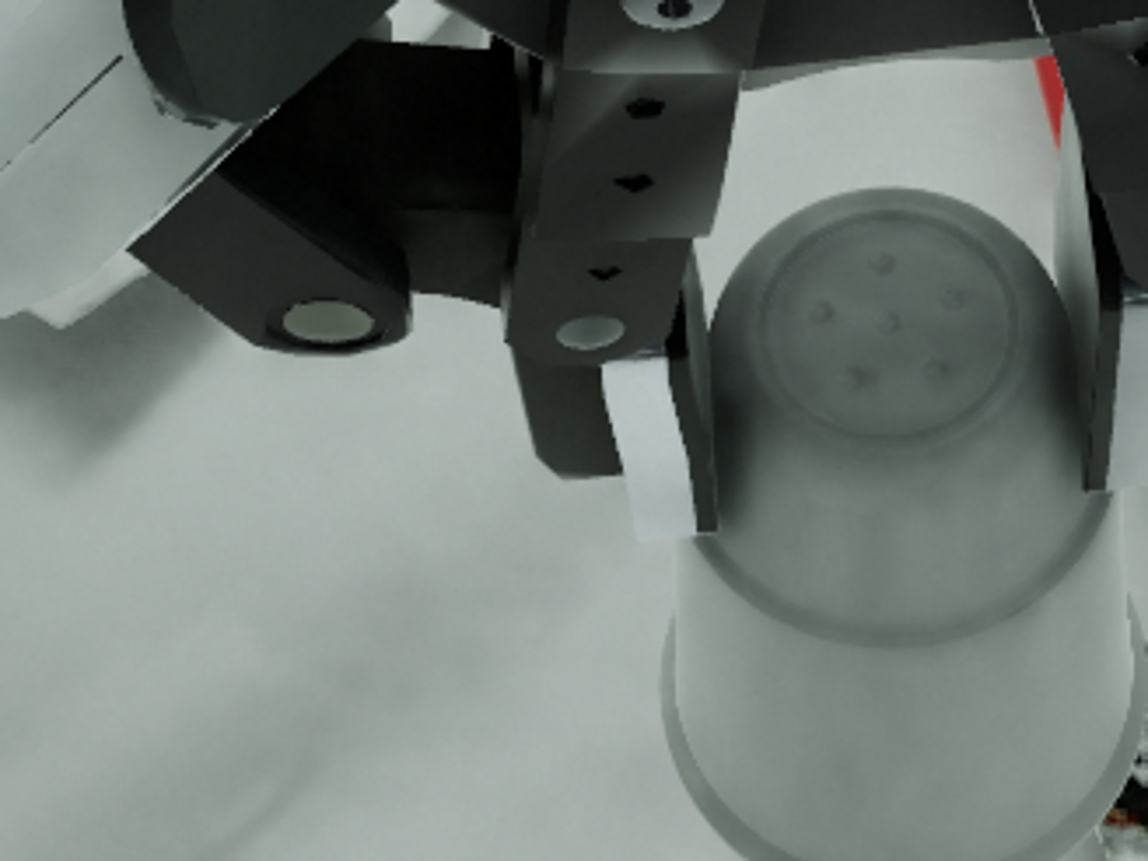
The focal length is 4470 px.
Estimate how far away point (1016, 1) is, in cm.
28.9
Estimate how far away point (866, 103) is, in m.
0.519
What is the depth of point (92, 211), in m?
0.165
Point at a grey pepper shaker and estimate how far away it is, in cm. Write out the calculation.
Location: (946, 614)
Endpoints: (672, 549), (1122, 549)
Size in the image = 1122 - 672 = 450 px
Physical size ≈ 3.7 cm
Distance = focal length × physical size / size in the image = 4470 × 3.7 / 450 = 36.8 cm
